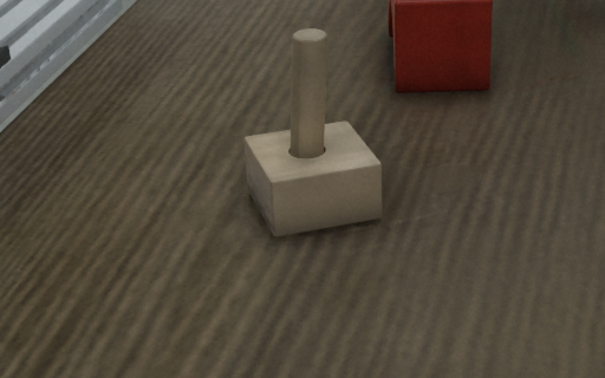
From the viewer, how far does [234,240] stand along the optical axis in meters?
0.335

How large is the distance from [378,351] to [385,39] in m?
0.193

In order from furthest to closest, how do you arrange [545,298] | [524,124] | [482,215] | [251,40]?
[251,40]
[524,124]
[482,215]
[545,298]

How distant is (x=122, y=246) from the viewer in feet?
1.099

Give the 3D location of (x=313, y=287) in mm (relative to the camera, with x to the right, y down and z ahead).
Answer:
(3, 24, 313)

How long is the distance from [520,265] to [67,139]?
151 mm

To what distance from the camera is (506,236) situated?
1.086ft

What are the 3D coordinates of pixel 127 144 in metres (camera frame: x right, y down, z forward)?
(-0.053, -0.013, 0.390)

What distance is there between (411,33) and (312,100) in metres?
0.084

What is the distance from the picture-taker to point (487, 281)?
0.312m

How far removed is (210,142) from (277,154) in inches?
2.05

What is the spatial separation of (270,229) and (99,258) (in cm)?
4.5

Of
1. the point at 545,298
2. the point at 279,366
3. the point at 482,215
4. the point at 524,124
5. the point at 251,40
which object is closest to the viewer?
the point at 279,366

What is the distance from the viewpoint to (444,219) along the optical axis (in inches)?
13.41

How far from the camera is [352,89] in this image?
0.420 meters

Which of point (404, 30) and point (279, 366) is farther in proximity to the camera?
point (404, 30)

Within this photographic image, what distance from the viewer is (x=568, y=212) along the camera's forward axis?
34.1 cm

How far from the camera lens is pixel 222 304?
308 mm

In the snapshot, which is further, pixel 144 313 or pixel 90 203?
pixel 90 203

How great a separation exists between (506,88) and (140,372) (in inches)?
7.14

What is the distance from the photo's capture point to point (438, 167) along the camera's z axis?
0.368 m

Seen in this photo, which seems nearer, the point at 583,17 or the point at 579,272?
the point at 579,272

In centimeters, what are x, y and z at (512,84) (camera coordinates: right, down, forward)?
(6.8, -3.4, 41.8)
